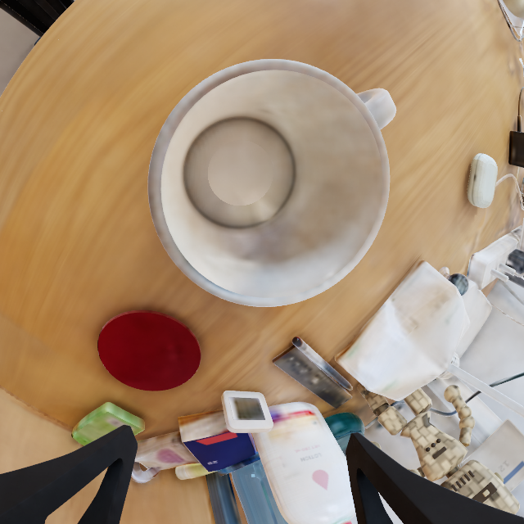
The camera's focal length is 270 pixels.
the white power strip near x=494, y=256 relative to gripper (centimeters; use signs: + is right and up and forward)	(+29.6, +4.7, +16.4)
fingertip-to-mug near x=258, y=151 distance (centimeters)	15.3
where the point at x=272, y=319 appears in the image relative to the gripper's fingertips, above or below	above
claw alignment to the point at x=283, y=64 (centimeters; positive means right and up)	(+1.6, +13.6)
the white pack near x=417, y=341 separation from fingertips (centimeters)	18.6
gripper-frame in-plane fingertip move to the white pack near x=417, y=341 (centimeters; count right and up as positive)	(+14.7, -2.1)
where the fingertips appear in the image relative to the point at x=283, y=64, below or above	below
